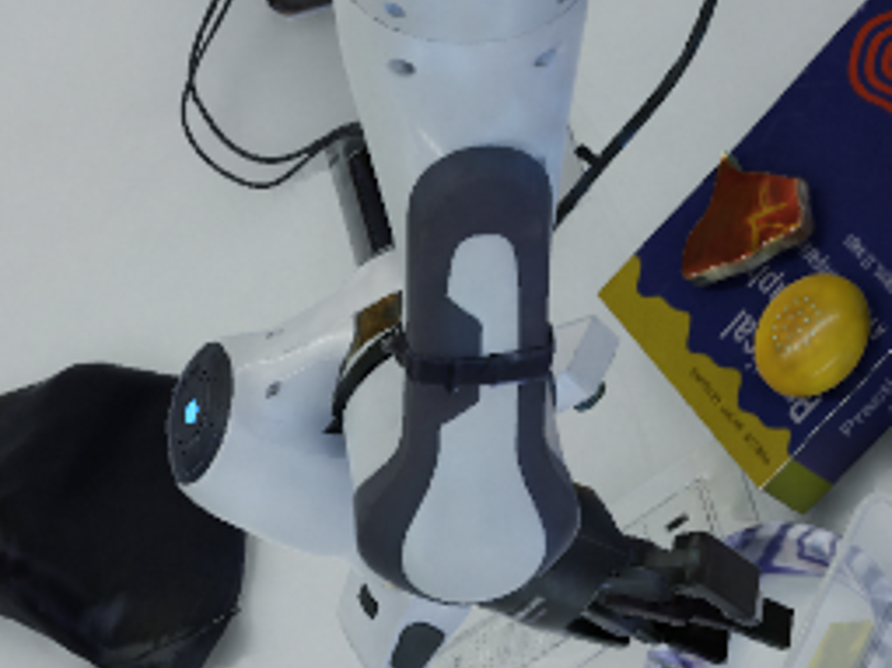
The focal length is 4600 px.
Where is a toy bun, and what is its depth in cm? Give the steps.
Pixel: (806, 320)
Edge pixels: (782, 394), (841, 276)
Apparent size = √((841 − 782)² + (394 − 276)²) = 132 px
Actual size ≈ 6.9 cm
Distance = focal length × actual size / apparent size = 4600 × 6.9 / 132 = 240.5 cm
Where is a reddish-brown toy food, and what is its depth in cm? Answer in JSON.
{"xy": [757, 215], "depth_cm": 245.1}
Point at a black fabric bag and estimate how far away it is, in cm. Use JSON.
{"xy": [92, 498], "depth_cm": 273.0}
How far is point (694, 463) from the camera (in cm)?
249.0
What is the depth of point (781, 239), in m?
2.435
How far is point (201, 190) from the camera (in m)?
2.856
